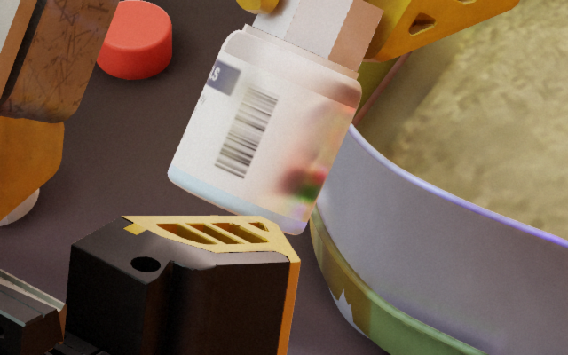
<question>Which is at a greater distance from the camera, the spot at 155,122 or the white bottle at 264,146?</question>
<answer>The spot at 155,122.</answer>
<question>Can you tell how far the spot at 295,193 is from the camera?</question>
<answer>Maybe 54 cm.</answer>
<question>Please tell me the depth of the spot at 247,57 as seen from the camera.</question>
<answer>54 cm, roughly.</answer>
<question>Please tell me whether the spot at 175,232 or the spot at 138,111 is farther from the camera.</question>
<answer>That's the spot at 138,111.</answer>
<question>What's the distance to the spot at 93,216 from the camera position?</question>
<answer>Around 76 cm.</answer>
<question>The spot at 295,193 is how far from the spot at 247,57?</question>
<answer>Roughly 3 cm.</answer>
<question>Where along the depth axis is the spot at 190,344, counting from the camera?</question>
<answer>About 46 cm from the camera.</answer>
